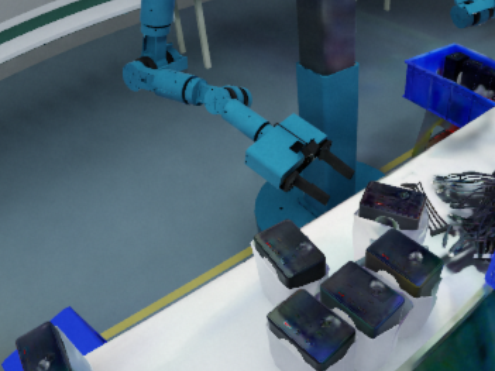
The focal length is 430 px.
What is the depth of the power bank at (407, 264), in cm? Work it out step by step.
Physical span ≈ 11.6 cm
Edges: (372, 242), (436, 283)
Span in the image = sqrt((436 - 372)^2 + (283 - 242)^2) = 76 px
Depth = focal length * physical span / span in the image = 430 * 11.6 / 76 = 65.6 cm
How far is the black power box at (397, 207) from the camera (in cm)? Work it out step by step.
Physical span ≈ 10.5 cm
Edges: (361, 198), (422, 214)
Span in the image = sqrt((422 - 361)^2 + (214 - 198)^2) = 63 px
Depth = focal length * physical span / span in the image = 430 * 10.5 / 63 = 71.7 cm
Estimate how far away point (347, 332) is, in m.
0.53
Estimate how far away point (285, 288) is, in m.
0.61
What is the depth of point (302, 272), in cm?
60.4
